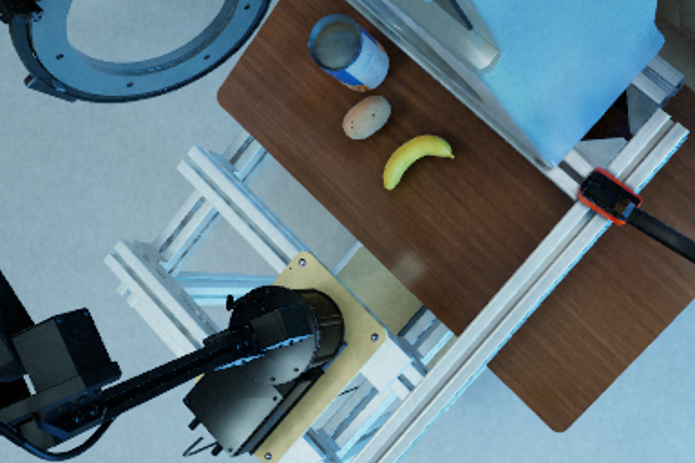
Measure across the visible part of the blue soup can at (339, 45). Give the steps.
Real size ≈ 10.0 cm
Edge pixels: (315, 24), (381, 82)
Size in the image = √((381 - 315)² + (82 - 24)²) = 88 px
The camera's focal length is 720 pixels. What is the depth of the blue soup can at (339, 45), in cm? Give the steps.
Depth = focal length × real size / size in the image = 720 × 10.0 / 88 = 81.8 cm
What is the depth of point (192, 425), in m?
0.801
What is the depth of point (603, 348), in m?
0.775
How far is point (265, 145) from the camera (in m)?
0.891
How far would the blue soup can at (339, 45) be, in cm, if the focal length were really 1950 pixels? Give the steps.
Depth = focal length × real size / size in the image = 1950 × 10.0 / 88 = 221.6 cm
